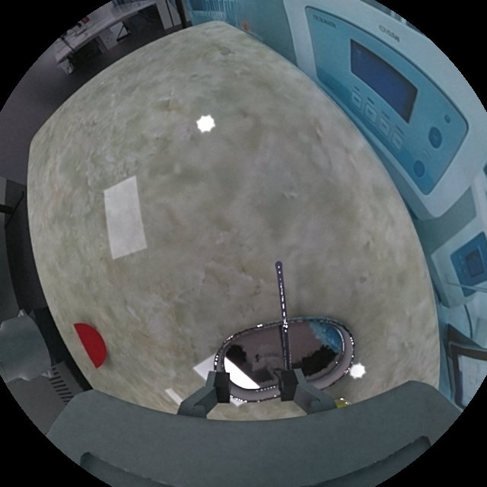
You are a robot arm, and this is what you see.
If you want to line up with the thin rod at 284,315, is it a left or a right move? right
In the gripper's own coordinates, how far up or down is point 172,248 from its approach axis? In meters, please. up by 0.076 meters
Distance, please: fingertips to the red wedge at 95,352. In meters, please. ~0.283 meters
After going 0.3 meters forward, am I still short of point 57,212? no
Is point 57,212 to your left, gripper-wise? yes
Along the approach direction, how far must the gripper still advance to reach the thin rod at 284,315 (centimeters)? ~8.8 centimeters
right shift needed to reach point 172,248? no
